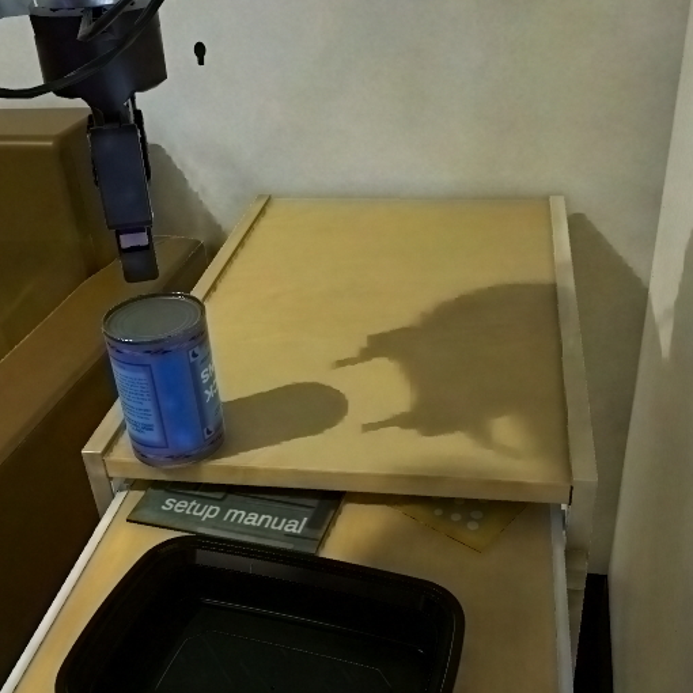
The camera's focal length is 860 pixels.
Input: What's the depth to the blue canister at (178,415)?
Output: 63 centimetres.
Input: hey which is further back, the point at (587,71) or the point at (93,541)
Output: The more distant is the point at (587,71).
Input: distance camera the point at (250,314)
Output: Roughly 86 centimetres.
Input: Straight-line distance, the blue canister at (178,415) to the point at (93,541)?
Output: roughly 12 centimetres
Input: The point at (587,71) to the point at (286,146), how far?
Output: 39 centimetres or so.
